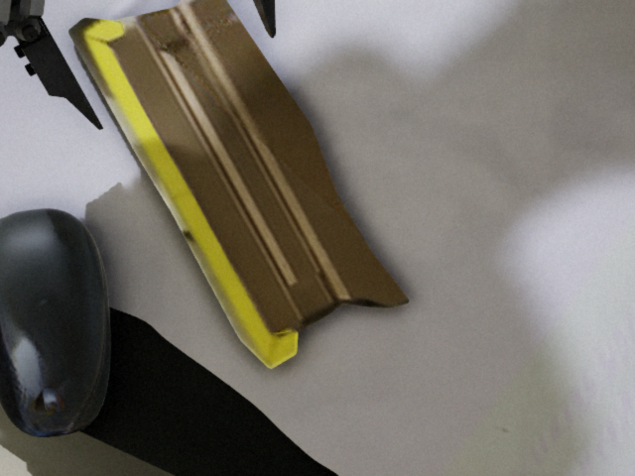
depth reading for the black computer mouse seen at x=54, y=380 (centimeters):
48.7
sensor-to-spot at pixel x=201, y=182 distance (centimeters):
51.5
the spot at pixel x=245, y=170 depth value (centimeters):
51.7
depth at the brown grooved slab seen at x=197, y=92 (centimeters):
51.9
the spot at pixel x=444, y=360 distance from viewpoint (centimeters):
51.8
